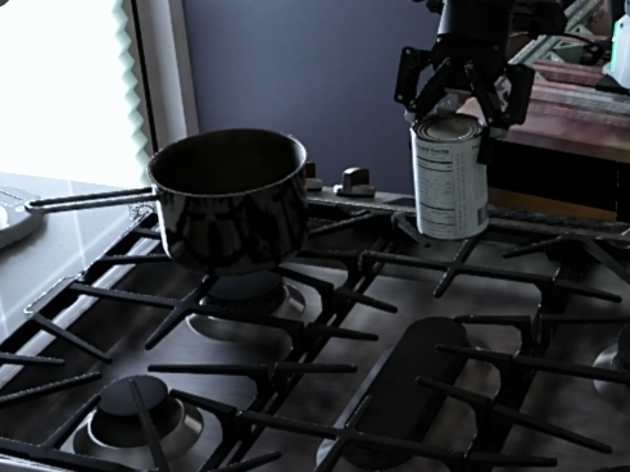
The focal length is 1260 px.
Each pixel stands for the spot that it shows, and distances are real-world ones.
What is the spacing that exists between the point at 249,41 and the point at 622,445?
72.37 inches

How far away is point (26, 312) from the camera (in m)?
1.408

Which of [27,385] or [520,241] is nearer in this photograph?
[27,385]

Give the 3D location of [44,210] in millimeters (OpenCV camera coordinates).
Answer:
(-265, -25, 1271)

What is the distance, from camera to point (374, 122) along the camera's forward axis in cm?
280.4

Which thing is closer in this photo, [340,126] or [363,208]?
[363,208]

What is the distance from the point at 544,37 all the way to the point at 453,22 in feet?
2.537

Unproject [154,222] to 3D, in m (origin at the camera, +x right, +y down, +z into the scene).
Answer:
(-0.188, -0.016, 1.508)

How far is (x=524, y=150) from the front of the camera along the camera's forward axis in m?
1.845

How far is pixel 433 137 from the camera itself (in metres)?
1.254

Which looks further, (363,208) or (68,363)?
(363,208)

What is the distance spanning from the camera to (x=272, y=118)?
291.1 cm

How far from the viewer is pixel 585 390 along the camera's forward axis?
1248mm

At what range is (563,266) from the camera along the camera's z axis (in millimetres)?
1372

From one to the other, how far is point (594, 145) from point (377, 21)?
1049 mm

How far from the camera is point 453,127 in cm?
127.3

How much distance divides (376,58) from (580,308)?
4.700 ft
